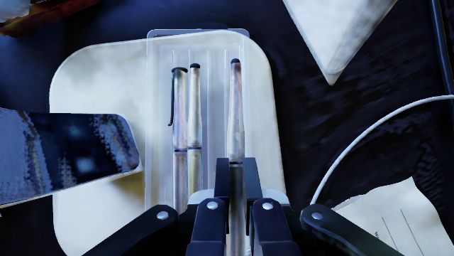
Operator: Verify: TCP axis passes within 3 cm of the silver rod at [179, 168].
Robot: No.
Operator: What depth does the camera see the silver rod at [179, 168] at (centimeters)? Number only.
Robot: 18.1
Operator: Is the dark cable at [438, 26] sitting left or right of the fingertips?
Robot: right
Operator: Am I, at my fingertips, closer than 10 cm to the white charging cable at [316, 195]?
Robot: Yes.
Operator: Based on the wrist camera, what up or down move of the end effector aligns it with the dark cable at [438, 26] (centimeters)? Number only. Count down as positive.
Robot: -7.5
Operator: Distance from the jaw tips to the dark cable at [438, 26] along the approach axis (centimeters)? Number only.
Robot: 10.1
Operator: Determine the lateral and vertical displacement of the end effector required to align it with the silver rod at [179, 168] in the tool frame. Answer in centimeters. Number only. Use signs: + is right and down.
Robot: [-3.8, 1.4]
